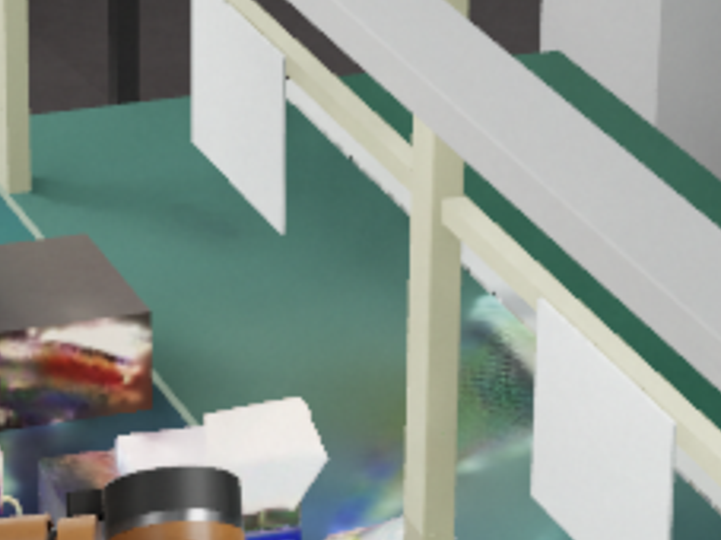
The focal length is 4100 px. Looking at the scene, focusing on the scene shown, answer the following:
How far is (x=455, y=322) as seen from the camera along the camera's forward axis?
4.194 meters

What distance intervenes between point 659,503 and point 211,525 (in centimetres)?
43.1

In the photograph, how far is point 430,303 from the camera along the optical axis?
4175 millimetres

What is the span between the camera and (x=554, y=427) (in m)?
3.925

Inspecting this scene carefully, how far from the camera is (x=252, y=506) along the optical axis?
4.474 m

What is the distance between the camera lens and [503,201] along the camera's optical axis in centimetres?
565.6

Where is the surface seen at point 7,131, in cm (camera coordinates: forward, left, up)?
(562.4, 48.1, 18.8)

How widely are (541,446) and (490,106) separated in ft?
2.537

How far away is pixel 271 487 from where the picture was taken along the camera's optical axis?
14.823 ft

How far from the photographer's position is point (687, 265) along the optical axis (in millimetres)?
2963

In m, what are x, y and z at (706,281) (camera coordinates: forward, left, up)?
(2.936, -0.248, -0.008)

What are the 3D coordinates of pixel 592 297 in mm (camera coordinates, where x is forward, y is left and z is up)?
(5357, -303, -35)

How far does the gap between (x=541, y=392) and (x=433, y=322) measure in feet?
0.879

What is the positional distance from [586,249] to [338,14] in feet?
1.676

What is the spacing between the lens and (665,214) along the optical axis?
3.051 metres

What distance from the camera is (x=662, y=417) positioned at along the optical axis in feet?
12.087
